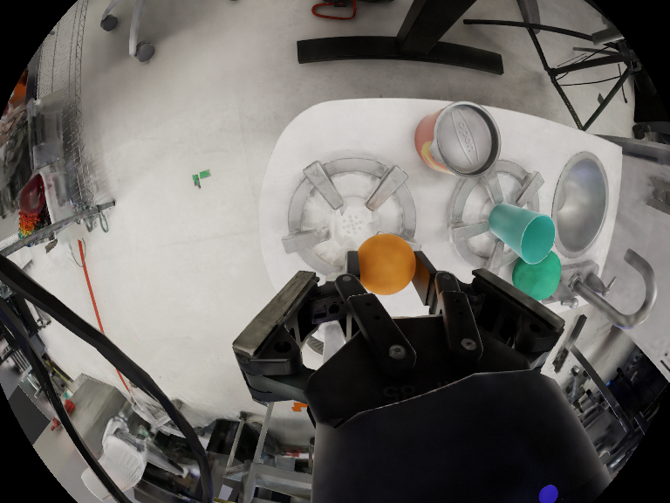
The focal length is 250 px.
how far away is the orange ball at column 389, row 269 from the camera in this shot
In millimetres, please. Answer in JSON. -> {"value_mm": 147}
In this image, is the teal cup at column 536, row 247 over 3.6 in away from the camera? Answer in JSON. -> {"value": true}
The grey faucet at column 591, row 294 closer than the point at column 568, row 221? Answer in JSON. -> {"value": true}
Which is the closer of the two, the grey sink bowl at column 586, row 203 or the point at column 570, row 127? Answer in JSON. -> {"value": "point at column 570, row 127"}
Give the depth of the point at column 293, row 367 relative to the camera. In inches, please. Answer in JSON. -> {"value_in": 3.0}
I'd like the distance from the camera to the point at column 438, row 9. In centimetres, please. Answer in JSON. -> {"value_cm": 25.6}
